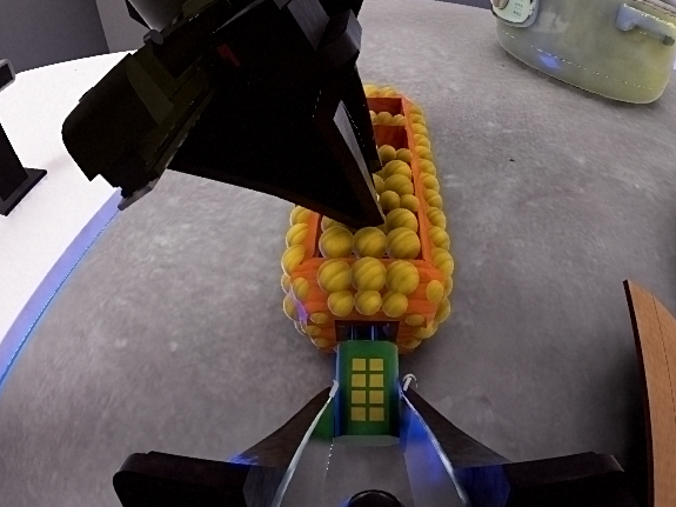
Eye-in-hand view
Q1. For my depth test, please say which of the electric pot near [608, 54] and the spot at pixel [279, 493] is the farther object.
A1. electric pot near [608, 54]

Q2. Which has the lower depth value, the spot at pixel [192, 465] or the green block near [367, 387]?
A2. spot at pixel [192, 465]

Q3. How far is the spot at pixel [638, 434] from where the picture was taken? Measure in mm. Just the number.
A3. 131

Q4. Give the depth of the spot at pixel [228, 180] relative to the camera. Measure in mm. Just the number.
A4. 112

